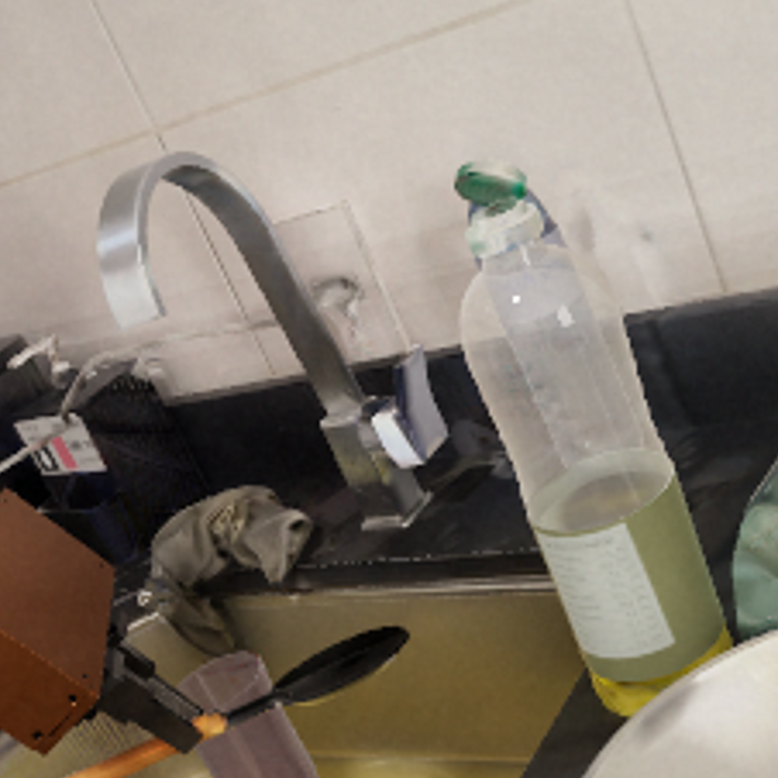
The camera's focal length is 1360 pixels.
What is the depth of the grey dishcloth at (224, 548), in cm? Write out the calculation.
Physical size ≈ 12.5 cm
Edges: (172, 629), (264, 489)
Apparent size = √((264 - 172)² + (629 - 489)²) = 168 px
Distance = focal length · physical size / apparent size = 1360 · 12.5 / 168 = 101.2 cm
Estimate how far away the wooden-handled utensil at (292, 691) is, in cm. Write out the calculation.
Physical size ≈ 13.0 cm
Edges: (203, 736), (409, 633)
Apparent size = √((409 - 203)² + (736 - 633)²) = 230 px
Distance = focal length · physical size / apparent size = 1360 · 13.0 / 230 = 76.9 cm
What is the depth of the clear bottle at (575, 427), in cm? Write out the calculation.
Physical size ≈ 6.5 cm
Edges: (509, 454), (646, 400)
Apparent size = √((646 - 509)² + (454 - 400)²) = 147 px
Distance = focal length · physical size / apparent size = 1360 · 6.5 / 147 = 60.1 cm
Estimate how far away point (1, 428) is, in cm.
113.8
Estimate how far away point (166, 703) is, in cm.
78.0
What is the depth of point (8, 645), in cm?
65.9
